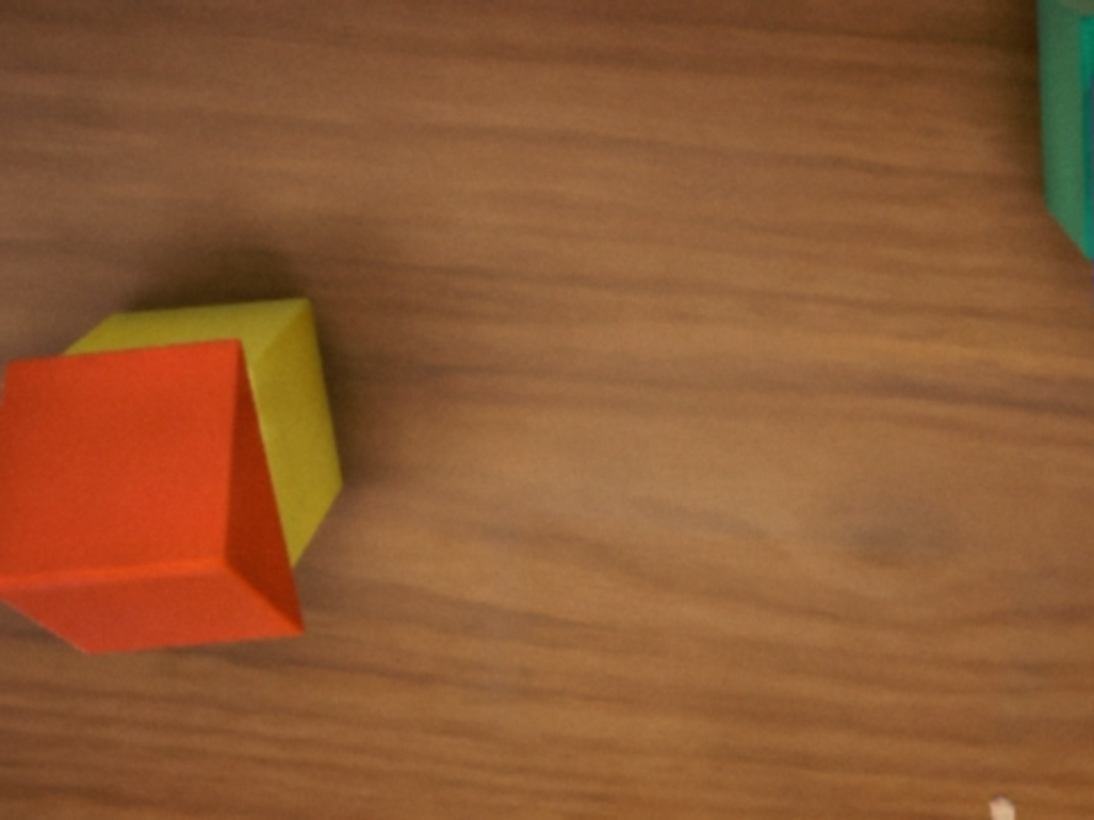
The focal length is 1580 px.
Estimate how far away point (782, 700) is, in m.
0.241
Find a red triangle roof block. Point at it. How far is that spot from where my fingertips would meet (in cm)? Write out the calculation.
Where the fingertips would meet: pixel (637, 501), depth ≈ 9.0 cm
Red triangle roof block: pixel (194, 527), depth ≈ 18.0 cm
Forward = object depth - fingertip depth = 18.0 - 9.0 = 9.0 cm
Right of the fingertips ≈ -5.5 cm
Down from the fingertips ≈ 0.8 cm
Distance = √(forward² + right² + down²) = √(9.0² + (-5.5)² + 0.8²) = 10.6 cm
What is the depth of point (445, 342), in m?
0.222
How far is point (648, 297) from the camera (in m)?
0.219
